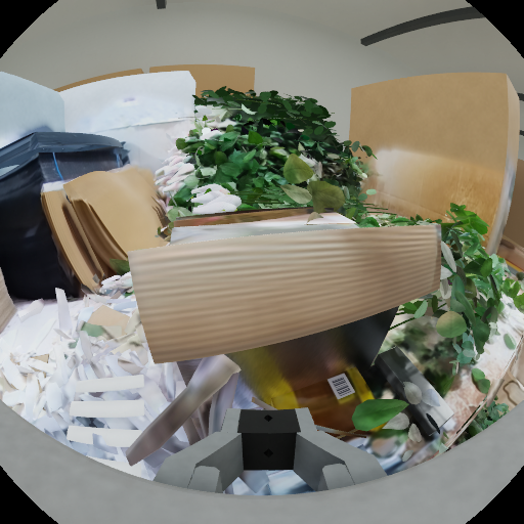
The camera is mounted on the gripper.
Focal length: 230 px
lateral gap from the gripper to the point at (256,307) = Left 0.5 centimetres.
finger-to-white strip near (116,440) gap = 16.0 centimetres.
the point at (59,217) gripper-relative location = Left 34.2 centimetres, up 15.1 centimetres and forward 18.9 centimetres.
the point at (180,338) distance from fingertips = 5.5 centimetres.
